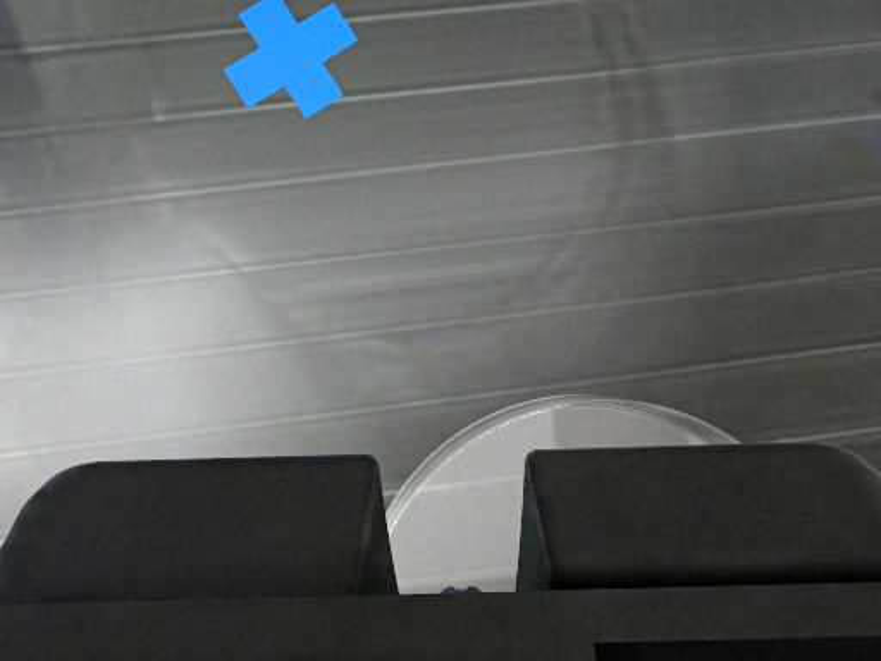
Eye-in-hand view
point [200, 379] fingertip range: 7 centimeters.
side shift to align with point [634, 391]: 4 centimeters right.
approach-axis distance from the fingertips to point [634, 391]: 4 centimeters.
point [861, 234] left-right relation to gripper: Right.
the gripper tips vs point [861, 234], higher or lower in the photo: Lower.
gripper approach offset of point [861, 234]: 6 centimeters.
